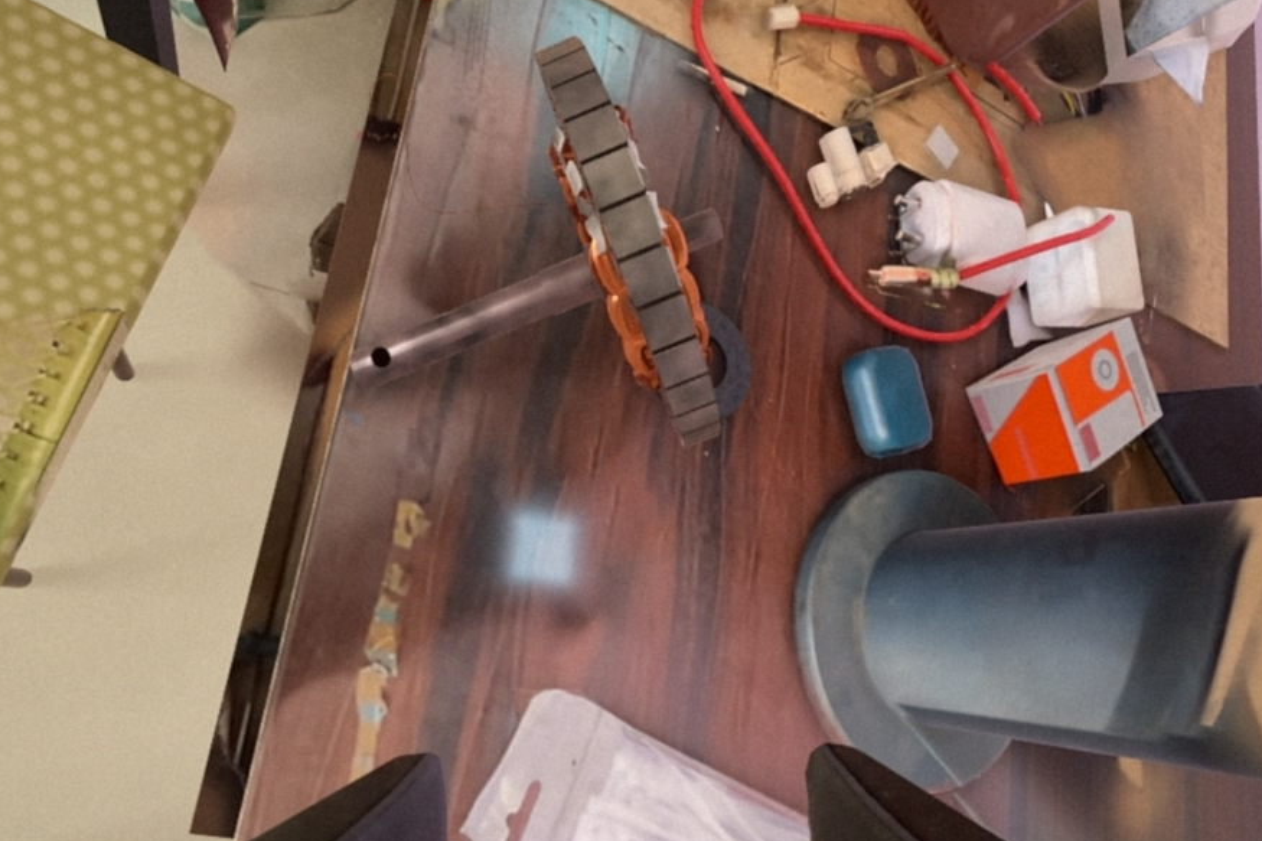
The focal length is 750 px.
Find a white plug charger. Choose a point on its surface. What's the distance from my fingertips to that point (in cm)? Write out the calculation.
Where the fingertips would meet: pixel (626, 794), depth: about 8.7 cm
White plug charger: pixel (967, 227), depth: about 37.4 cm
Forward = object depth - fingertip depth = 37.4 - 8.7 = 28.7 cm
Right of the fingertips: about 17.0 cm
Down from the fingertips: about -17.0 cm
Straight-line distance = sqrt(forward^2 + right^2 + down^2) = sqrt(28.7^2 + 17.0^2 + (-17.0)^2) = 37.4 cm
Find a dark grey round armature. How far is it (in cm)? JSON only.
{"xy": [645, 241], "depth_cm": 18.4}
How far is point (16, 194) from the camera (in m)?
0.463
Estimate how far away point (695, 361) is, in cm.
20.1
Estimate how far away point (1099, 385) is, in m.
0.366
